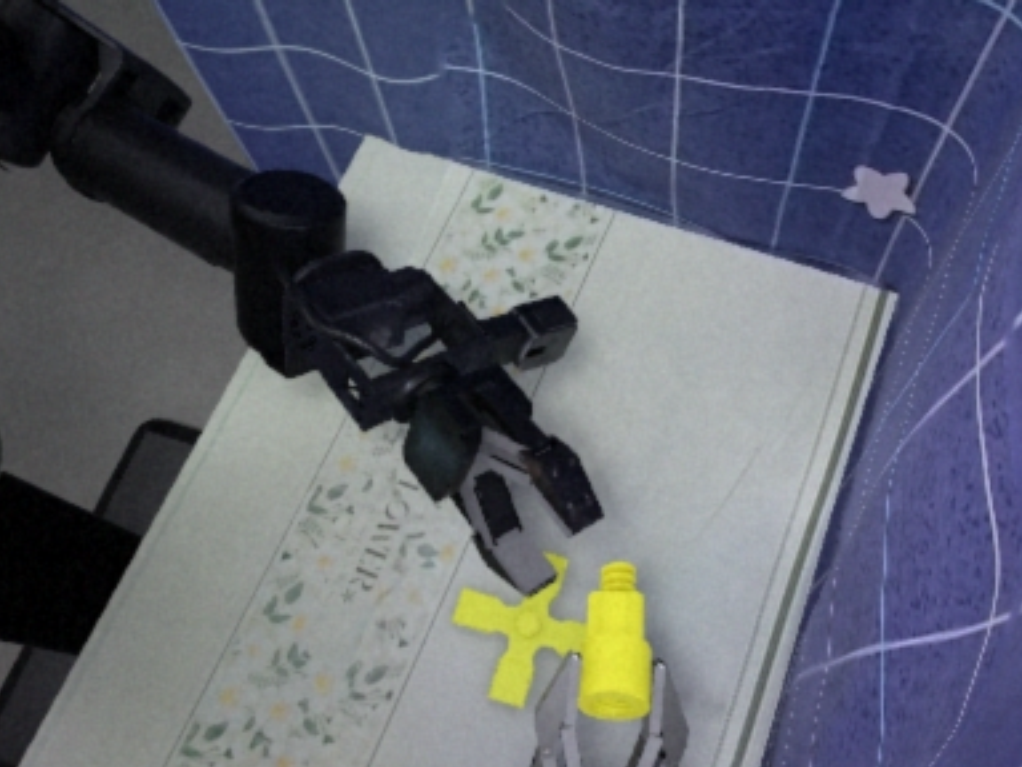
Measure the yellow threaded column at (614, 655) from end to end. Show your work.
True size ≈ 9.1 cm
Edges: (614, 562), (614, 718)
Apparent size = 718 - 562 = 156 px
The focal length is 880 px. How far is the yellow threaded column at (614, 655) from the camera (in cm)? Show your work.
Distance = focal length · true size / apparent size = 880 · 9.1 / 156 = 51.3 cm
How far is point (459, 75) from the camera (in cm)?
85.2
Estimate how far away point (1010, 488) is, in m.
0.335
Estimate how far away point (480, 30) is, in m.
0.799
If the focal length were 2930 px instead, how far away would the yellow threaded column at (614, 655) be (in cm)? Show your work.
Distance = focal length · true size / apparent size = 2930 · 9.1 / 156 = 170.9 cm
